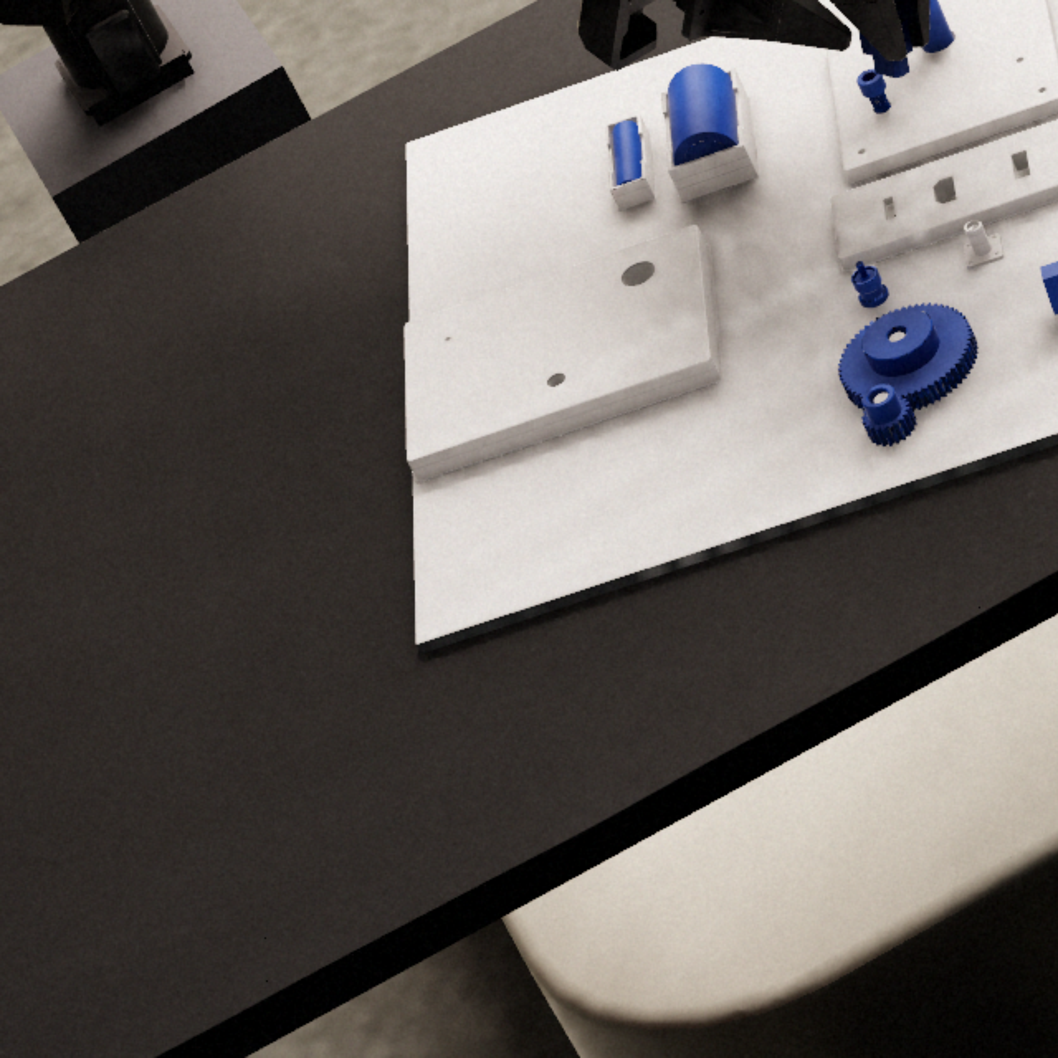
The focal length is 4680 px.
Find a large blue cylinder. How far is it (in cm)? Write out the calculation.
Location: (695, 108)
Edge pixels: (669, 116), (736, 110)
Size in the image = sqrt((736 - 669)**2 + (116 - 110)**2) = 67 px
Real size ~ 3.2 cm
Depth = focal length * real size / size in the image = 4680 * 3.2 / 67 = 223.5 cm
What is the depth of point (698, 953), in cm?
255.5
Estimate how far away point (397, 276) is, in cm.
229.5
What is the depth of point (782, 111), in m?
2.27
